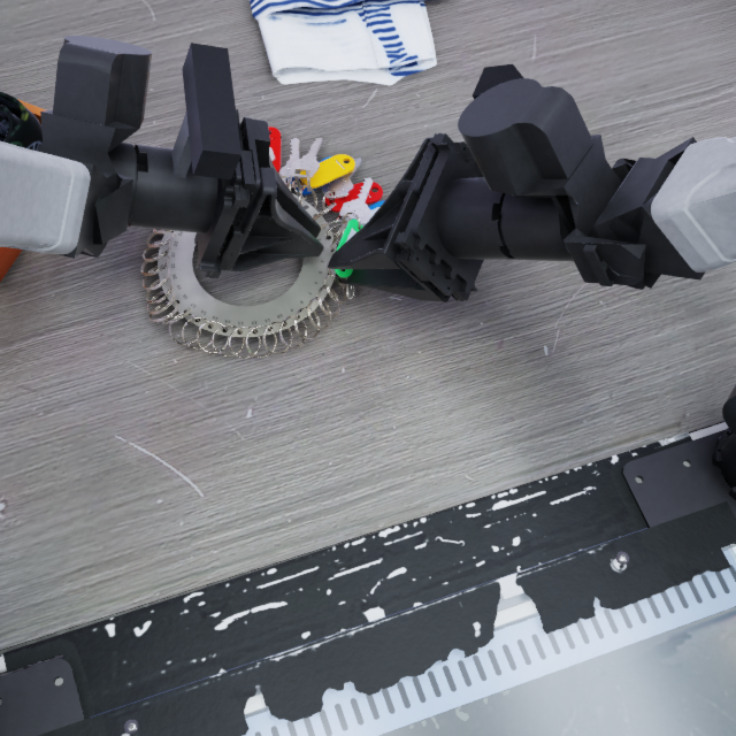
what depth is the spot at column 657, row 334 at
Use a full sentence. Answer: The spot at column 657, row 334 is at a depth of 91.7 cm.
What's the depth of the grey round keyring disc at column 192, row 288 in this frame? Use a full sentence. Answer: Along the camera's viewing axis, the grey round keyring disc at column 192, row 288 is 89.8 cm out.
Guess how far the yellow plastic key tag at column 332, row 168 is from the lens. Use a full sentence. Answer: The camera sees the yellow plastic key tag at column 332, row 168 at a depth of 95.9 cm.
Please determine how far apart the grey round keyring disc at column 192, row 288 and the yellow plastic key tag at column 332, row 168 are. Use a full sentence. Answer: The yellow plastic key tag at column 332, row 168 lies at a distance from the grey round keyring disc at column 192, row 288 of about 16.1 cm.
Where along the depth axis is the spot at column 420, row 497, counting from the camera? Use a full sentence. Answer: The distance from the camera to the spot at column 420, row 497 is 84.0 cm.
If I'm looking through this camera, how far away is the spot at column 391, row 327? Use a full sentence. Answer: The camera sees the spot at column 391, row 327 at a depth of 90.5 cm.
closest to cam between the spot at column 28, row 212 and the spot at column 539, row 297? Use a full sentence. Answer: When the spot at column 28, row 212 and the spot at column 539, row 297 are compared by distance to the camera, the closer is the spot at column 28, row 212.
